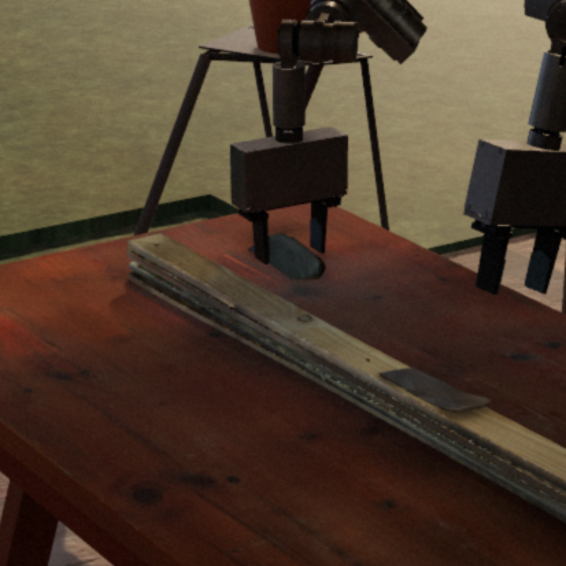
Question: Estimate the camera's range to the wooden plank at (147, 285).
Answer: 2.65 m

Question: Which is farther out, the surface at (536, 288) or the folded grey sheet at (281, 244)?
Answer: the folded grey sheet at (281, 244)

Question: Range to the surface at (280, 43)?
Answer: 2.61 m

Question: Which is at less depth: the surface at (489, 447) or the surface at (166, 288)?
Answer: the surface at (489, 447)

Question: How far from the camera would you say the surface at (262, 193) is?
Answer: 2.66 m

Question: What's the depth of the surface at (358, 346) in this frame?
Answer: 2.37 m

